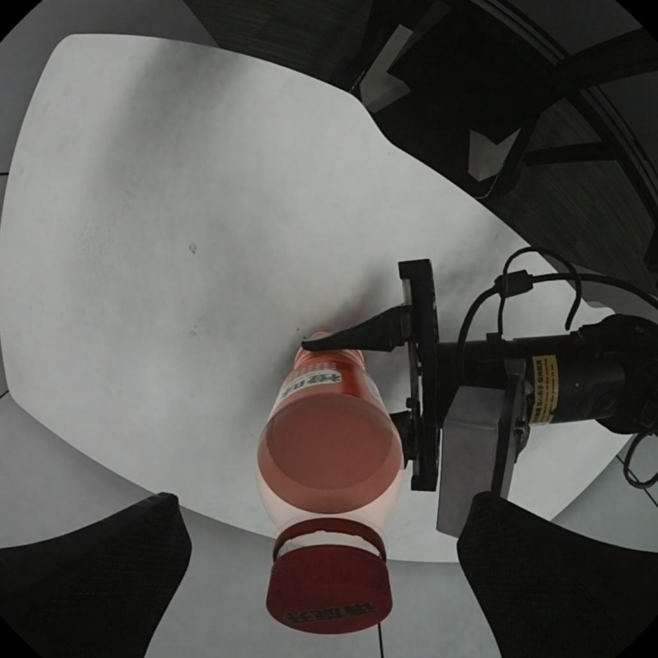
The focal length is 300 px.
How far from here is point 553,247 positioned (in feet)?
3.17

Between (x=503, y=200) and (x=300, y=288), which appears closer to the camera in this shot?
(x=300, y=288)

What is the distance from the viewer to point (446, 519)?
0.344 ft

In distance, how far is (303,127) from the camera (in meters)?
0.21

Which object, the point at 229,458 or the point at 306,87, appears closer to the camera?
the point at 306,87

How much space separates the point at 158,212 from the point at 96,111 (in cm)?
15.1

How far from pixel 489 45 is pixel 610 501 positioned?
1.01 m

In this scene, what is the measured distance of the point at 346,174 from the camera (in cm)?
23.1

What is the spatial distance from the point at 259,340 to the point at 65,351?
0.931 feet

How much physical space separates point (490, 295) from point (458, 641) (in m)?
0.71

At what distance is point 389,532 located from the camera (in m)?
0.44

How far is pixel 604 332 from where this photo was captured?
0.428 ft

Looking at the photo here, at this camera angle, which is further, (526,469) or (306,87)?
(526,469)

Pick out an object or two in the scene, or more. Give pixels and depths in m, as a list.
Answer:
- red bottle cap (353, 587): 0.045 m

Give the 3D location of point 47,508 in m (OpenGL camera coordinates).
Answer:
(-0.443, -0.283, -0.262)

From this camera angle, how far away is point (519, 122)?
0.53m

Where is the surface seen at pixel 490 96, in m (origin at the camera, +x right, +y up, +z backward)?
(0.393, 0.565, -0.499)

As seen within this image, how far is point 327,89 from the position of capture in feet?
0.65
